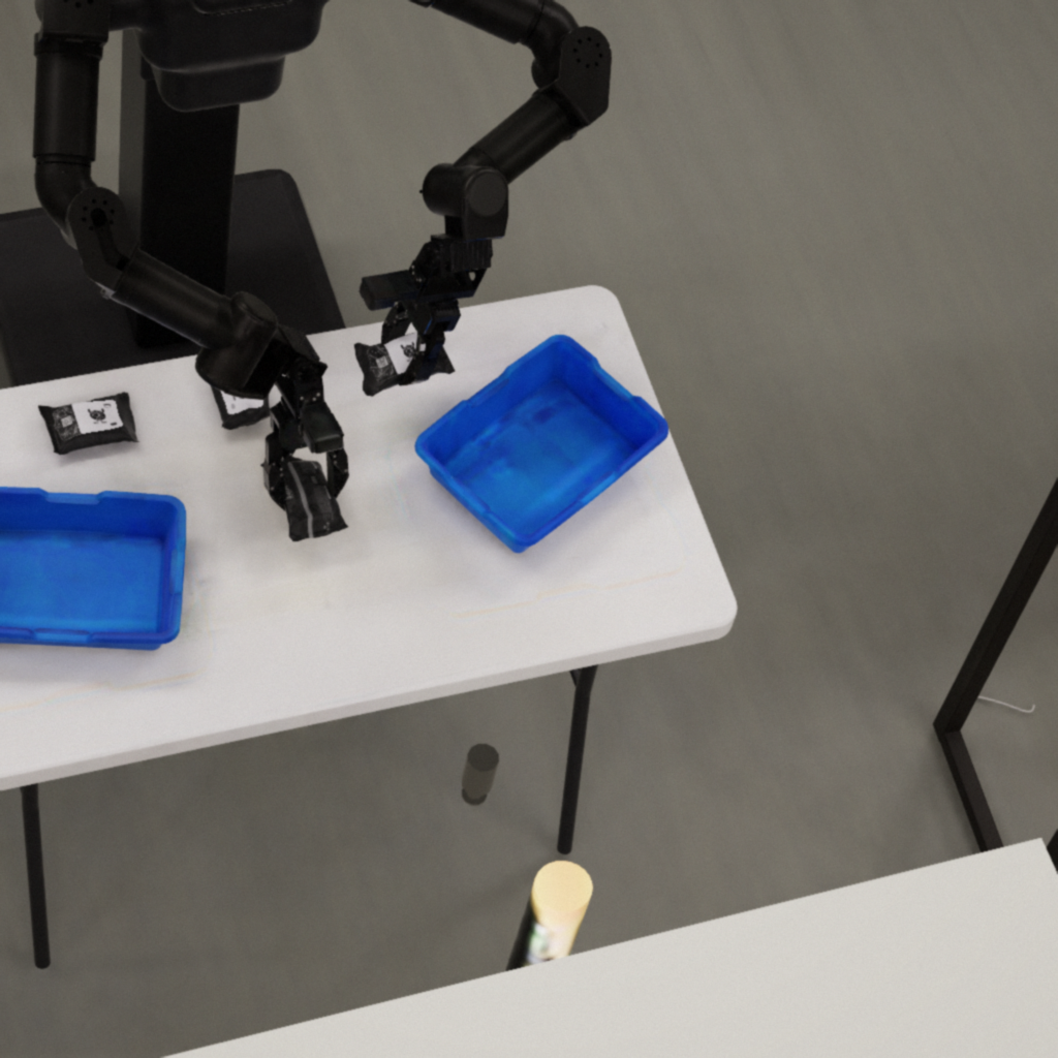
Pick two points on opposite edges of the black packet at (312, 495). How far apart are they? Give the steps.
Physical size ≈ 7.2 cm
Endpoints: (284, 501), (331, 492)
Size in pixels = √((331 - 284)² + (501 - 492)²) = 48 px
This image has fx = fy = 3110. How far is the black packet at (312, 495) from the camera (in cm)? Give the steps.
Distance from the camera = focal length · physical size / size in pixels = 3110 · 7.2 / 48 = 466.5 cm
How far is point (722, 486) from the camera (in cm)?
553.4
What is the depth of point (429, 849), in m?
5.07
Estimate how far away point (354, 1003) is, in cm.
491.2
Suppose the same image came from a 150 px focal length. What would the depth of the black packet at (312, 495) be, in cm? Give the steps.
Distance from the camera = focal length · physical size / size in pixels = 150 · 7.2 / 48 = 22.5 cm
